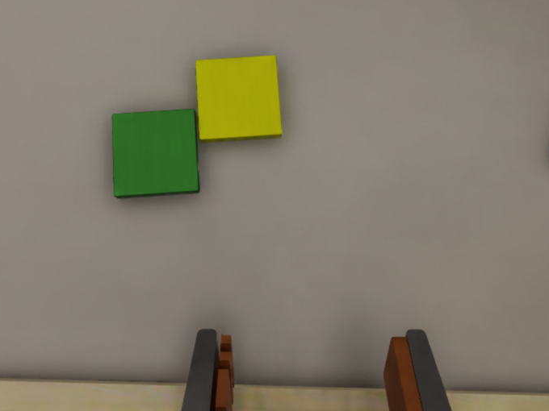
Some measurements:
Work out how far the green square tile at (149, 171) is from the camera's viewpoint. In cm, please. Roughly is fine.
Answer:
about 17 cm
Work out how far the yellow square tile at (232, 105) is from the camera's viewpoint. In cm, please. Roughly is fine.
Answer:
about 17 cm
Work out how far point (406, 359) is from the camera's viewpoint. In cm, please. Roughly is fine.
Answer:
about 11 cm
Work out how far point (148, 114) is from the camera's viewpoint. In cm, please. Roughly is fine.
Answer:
about 17 cm
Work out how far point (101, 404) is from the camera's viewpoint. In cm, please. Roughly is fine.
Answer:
about 15 cm
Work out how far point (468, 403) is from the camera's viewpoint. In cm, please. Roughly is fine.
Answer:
about 16 cm
